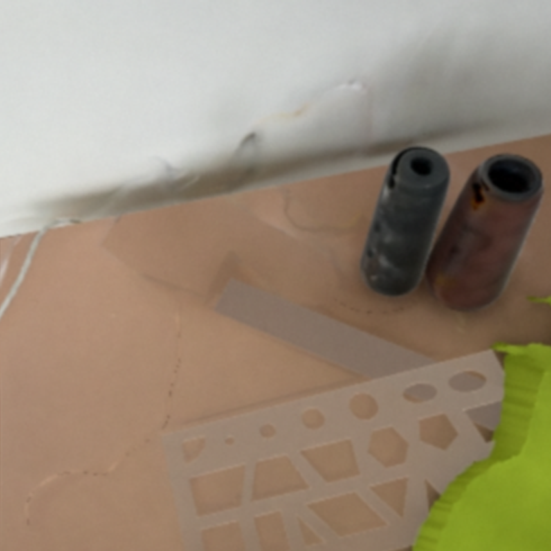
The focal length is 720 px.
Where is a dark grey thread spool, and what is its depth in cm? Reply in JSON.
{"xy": [406, 211], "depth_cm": 39.5}
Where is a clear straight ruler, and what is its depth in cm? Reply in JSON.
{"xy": [341, 348], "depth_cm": 45.2}
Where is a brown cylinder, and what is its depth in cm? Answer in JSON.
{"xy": [503, 184], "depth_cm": 40.7}
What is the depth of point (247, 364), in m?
0.453
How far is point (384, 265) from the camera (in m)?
0.443
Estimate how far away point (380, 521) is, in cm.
39.3
